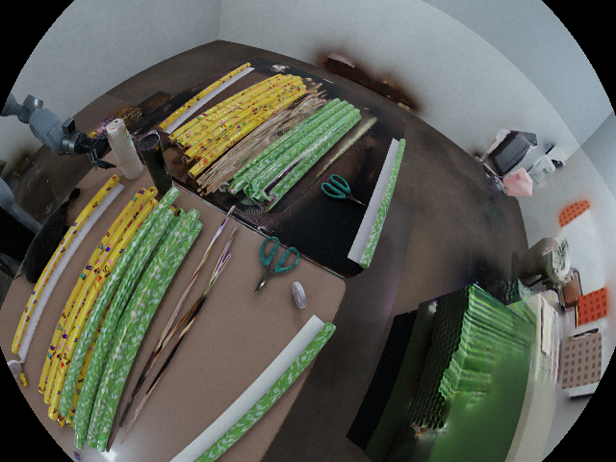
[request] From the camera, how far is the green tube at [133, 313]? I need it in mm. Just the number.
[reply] 365
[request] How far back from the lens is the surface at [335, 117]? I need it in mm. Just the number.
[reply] 831
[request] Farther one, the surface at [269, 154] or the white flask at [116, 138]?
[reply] surface at [269, 154]
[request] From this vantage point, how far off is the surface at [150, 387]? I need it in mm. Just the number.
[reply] 332
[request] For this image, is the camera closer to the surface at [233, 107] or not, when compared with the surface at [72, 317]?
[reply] No.
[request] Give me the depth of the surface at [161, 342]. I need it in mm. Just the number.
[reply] 390
